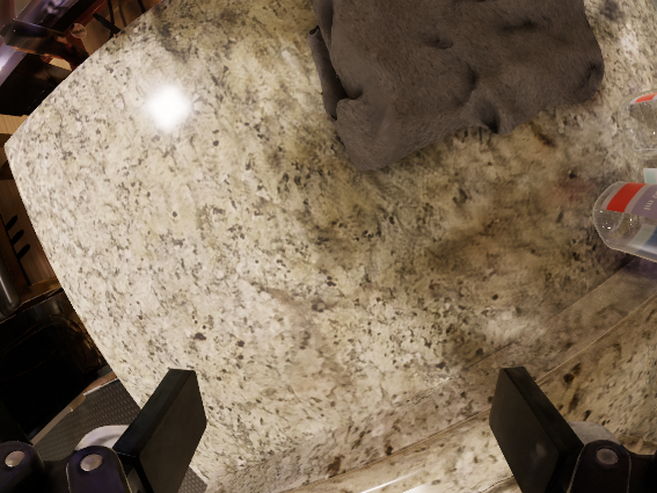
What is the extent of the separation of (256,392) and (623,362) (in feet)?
1.10

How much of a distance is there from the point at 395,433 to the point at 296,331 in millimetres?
133

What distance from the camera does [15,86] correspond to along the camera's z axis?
1.317ft

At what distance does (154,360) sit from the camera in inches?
13.61

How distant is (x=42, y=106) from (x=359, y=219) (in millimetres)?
368

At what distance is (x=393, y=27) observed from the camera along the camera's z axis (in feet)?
0.74

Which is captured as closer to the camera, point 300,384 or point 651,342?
point 651,342

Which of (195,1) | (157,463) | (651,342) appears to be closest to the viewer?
(157,463)

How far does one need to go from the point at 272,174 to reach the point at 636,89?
401mm

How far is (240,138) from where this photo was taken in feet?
0.99

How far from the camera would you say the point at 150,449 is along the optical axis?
0.06 metres

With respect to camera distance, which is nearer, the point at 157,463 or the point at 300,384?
the point at 157,463

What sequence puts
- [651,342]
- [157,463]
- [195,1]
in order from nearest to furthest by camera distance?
[157,463] → [651,342] → [195,1]

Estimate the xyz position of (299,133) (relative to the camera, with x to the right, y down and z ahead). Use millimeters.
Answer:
(-25, -95, 300)

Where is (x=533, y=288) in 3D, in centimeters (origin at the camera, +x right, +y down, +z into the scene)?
(20.0, 4.1, 31.9)

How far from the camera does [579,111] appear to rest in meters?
0.28

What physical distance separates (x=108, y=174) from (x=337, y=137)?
225mm

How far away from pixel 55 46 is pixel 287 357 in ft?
1.41

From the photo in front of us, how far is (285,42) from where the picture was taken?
0.935 ft

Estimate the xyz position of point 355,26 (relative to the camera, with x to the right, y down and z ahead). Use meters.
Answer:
(0.017, -0.149, 0.217)

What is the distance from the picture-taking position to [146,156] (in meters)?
0.31

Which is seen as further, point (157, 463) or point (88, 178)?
point (88, 178)

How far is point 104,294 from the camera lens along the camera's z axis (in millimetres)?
334
